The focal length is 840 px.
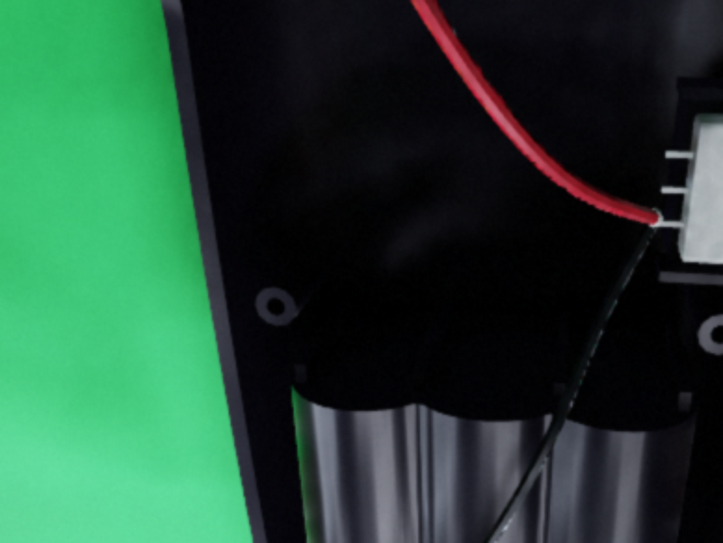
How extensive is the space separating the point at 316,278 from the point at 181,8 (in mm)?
30

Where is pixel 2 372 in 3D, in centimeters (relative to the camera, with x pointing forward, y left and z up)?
(12.0, 4.8, -1.4)

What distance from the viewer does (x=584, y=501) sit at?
8.1 cm

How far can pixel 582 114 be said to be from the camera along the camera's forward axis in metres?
0.09

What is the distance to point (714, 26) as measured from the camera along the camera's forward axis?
8.2 centimetres

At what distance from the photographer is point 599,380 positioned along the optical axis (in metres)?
0.09

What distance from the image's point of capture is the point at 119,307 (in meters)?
0.11

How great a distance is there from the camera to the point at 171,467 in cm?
12.2

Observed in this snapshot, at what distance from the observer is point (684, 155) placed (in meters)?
0.07

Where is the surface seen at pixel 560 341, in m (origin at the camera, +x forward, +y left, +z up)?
(0.090, -0.022, -0.008)

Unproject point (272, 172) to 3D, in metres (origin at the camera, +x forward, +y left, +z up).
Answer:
(0.093, 0.009, 0.010)

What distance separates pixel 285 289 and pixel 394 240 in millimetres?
18

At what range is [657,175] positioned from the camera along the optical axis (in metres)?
0.09

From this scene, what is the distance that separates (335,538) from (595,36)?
2.36 inches

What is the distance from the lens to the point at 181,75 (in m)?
0.08

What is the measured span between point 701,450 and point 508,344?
0.085 feet
